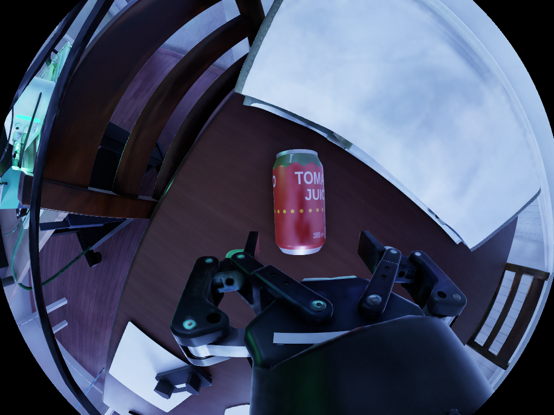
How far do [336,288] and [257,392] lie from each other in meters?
0.062

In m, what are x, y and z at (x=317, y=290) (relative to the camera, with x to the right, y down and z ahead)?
(0.019, 0.040, 0.086)

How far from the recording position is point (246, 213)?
0.280 m

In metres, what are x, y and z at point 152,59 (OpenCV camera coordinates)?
(-0.930, -1.109, 0.967)

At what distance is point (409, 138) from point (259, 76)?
20.2 centimetres

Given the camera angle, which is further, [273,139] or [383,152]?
[273,139]

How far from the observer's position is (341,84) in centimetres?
20.7

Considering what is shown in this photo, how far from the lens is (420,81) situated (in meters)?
0.166

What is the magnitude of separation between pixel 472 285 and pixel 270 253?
57.4 cm

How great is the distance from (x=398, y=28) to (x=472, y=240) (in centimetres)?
38.8

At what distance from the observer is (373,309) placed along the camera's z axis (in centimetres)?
6.4

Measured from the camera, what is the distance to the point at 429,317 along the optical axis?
3.5 centimetres

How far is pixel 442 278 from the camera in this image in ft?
0.257

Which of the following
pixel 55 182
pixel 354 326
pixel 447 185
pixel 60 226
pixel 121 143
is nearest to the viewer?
pixel 354 326

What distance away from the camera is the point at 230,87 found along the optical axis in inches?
13.38

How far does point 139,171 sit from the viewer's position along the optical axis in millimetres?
246

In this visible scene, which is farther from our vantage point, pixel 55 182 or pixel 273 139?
pixel 273 139
